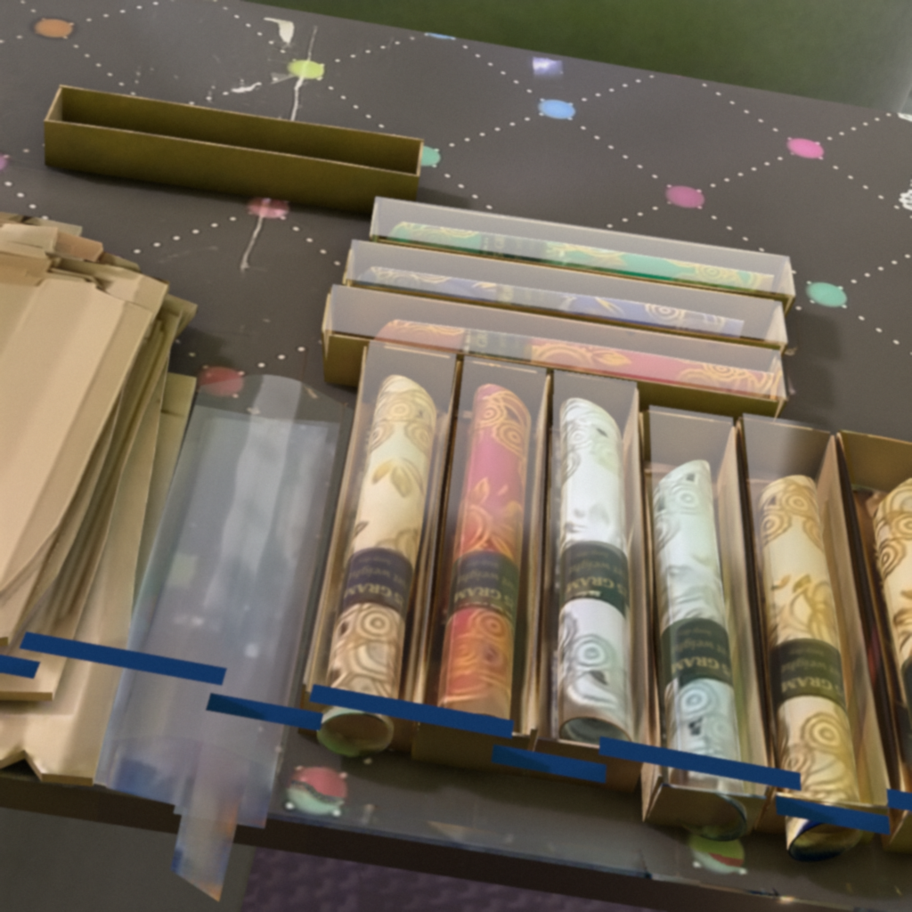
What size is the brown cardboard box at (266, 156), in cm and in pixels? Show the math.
Actual size ≈ 12.4 cm
Endpoints: (43, 123), (418, 179)
Size in the image = √((418 - 43)² + (179 - 123)²) = 379 px
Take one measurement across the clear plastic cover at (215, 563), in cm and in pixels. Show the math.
Actual size ≈ 4.4 cm
Endpoints: (149, 550), (318, 584)
Size in the image = √((318 - 149)² + (584 - 550)²) = 172 px
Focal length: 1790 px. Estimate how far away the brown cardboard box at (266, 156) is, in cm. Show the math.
Distance = focal length · actual size / size in the image = 1790 · 12.4 / 379 = 58.6 cm
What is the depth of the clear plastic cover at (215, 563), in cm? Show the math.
Distance = focal length · actual size / size in the image = 1790 · 4.4 / 172 = 45.8 cm
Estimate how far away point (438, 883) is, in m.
0.69
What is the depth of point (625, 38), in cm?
81.0
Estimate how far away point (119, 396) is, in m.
0.48
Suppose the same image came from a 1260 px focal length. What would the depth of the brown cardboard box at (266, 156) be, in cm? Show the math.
Distance = focal length · actual size / size in the image = 1260 · 12.4 / 379 = 41.2 cm
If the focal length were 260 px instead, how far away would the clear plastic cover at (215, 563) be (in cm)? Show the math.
Distance = focal length · actual size / size in the image = 260 · 4.4 / 172 = 6.7 cm
